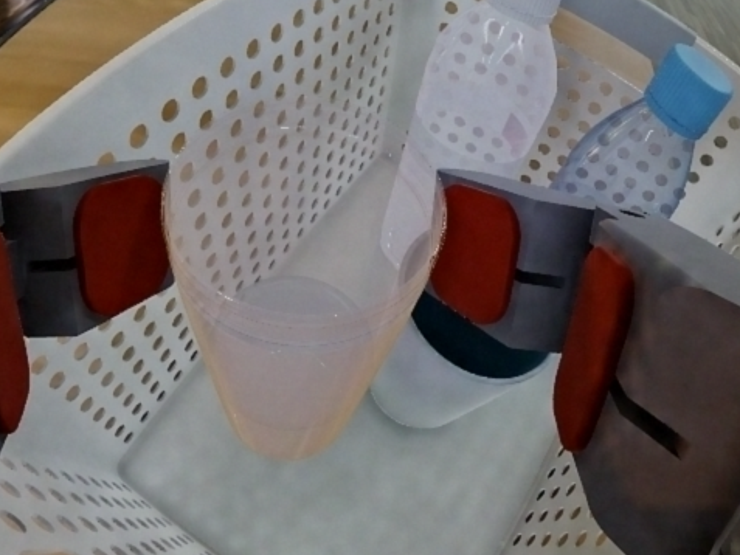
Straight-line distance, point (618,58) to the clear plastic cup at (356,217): 62.2 centimetres.
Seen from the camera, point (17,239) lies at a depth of 8.6 centimetres.
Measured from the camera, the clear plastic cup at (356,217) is 17.1 centimetres away.
